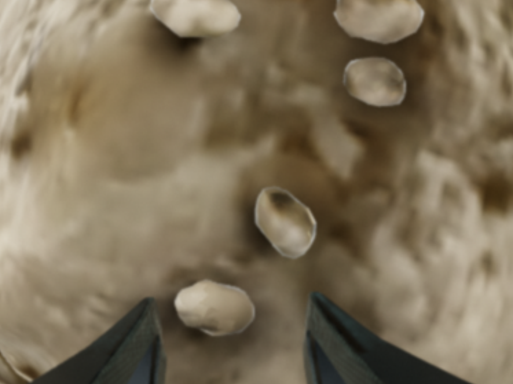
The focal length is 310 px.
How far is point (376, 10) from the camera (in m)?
0.065
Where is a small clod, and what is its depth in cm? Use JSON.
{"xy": [209, 313], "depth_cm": 8.6}
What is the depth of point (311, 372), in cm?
8.1
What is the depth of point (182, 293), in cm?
9.2
